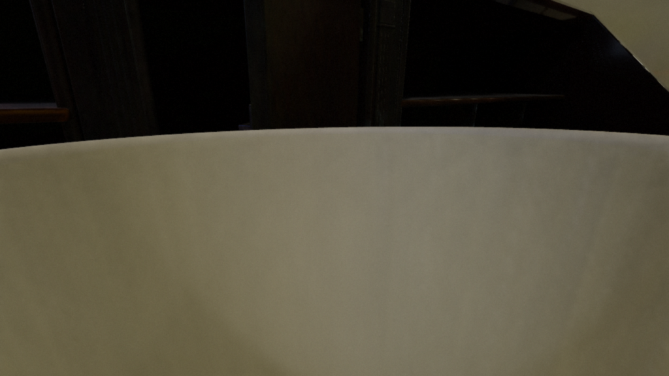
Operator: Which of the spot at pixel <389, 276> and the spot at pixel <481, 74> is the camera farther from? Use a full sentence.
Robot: For the spot at pixel <389, 276> versus the spot at pixel <481, 74>, the deeper object is the spot at pixel <481, 74>.
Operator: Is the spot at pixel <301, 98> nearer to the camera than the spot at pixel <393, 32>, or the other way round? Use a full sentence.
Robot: For the spot at pixel <393, 32> versus the spot at pixel <301, 98>, closer to the camera is the spot at pixel <301, 98>.
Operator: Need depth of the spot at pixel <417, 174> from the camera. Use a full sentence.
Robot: The range from the camera to the spot at pixel <417, 174> is 8.0 centimeters.
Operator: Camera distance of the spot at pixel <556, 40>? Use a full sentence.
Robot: The estimated depth of the spot at pixel <556, 40> from the camera is 48.5 centimeters.
